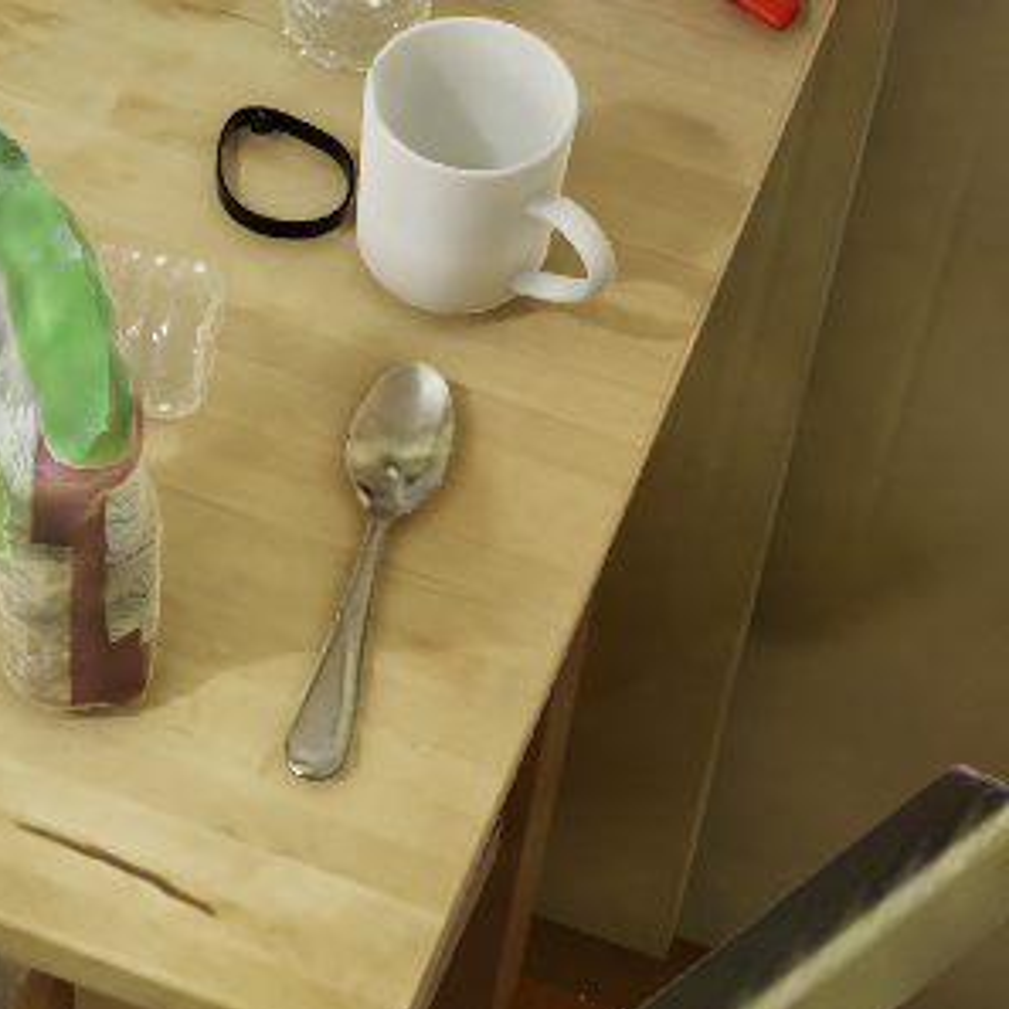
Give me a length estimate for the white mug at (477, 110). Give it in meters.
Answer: 0.11 m
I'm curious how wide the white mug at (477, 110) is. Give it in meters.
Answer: 0.08 m
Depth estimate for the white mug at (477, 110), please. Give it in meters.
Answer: 2.22 m
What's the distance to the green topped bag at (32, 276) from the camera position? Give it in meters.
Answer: 1.99 m
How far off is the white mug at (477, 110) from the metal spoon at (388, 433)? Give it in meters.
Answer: 0.14 m
